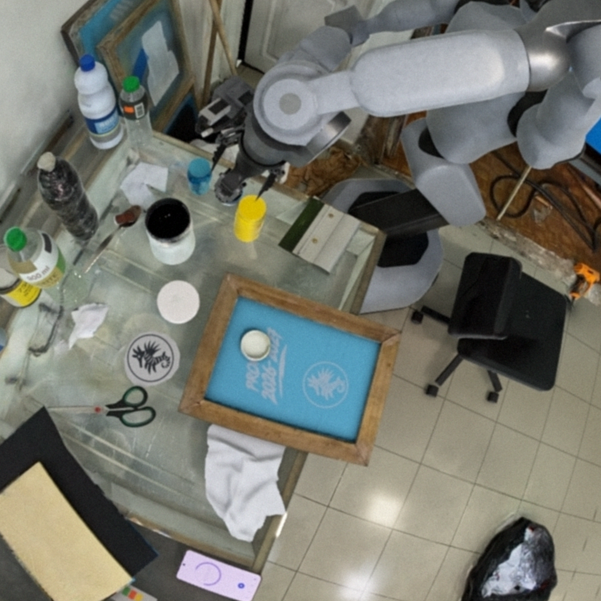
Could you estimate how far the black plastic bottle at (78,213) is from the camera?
It's 722 mm away.
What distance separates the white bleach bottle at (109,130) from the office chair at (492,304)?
~1160 mm
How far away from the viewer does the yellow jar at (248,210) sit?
Somewhere near 801 mm.
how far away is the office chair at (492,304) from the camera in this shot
Somewhere near 1219 mm.
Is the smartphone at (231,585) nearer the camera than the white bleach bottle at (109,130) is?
yes
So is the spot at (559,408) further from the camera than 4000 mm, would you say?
no
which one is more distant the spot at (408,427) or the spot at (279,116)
That would be the spot at (408,427).
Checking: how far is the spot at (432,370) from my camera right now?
About 1764 mm from the camera.
